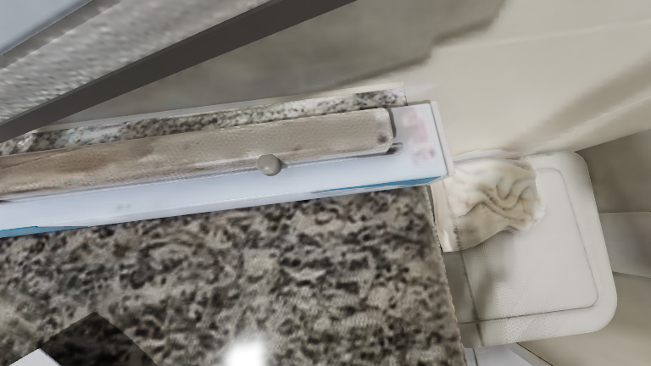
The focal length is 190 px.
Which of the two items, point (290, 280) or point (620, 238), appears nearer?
point (290, 280)

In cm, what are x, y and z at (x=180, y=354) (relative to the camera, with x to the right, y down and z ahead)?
(-8.7, 10.3, 11.6)

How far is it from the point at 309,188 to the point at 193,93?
10.8 cm

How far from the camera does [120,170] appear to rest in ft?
0.305

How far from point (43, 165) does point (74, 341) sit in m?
0.111

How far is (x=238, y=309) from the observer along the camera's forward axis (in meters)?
0.120

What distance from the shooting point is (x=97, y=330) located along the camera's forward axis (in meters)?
0.120

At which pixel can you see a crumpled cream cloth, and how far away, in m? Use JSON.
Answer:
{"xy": [509, 184], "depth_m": 0.348}

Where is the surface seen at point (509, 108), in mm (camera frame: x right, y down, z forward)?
(197, -80, 207)

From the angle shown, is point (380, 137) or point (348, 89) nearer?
point (380, 137)

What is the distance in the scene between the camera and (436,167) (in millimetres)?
107

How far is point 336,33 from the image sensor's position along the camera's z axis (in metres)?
0.103

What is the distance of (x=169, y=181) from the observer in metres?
0.106

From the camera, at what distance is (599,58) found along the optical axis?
146 mm

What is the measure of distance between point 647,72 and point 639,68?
20mm

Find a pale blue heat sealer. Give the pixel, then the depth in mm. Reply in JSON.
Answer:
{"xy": [350, 165], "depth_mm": 109}

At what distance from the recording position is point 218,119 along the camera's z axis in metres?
0.149

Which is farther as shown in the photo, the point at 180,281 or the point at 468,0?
the point at 180,281

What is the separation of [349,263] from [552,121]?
0.340 metres
